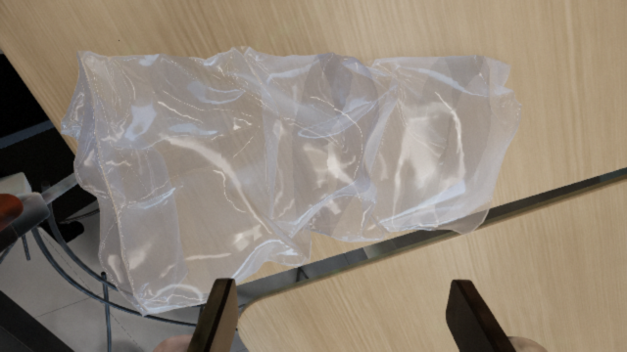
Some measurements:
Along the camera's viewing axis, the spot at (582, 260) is 359 millimetres out.
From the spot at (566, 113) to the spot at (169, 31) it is 334 millimetres.
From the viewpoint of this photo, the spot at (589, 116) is 298 millimetres away.
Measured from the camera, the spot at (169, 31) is 272 millimetres away.
